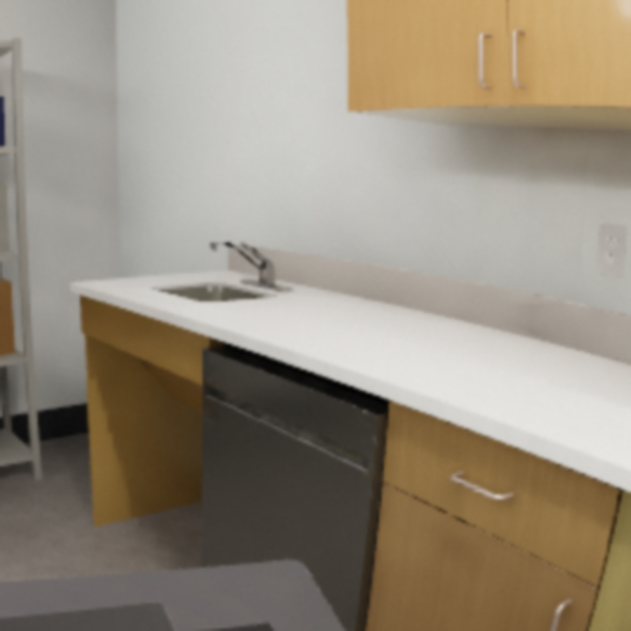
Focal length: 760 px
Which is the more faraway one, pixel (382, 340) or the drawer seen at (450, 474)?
Pixel (382, 340)
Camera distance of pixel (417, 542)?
128.2 centimeters
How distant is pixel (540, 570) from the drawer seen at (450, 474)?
22.1 centimeters
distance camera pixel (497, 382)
133.7 centimeters
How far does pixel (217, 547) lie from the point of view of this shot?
178.6 centimeters
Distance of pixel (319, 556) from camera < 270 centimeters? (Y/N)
Y
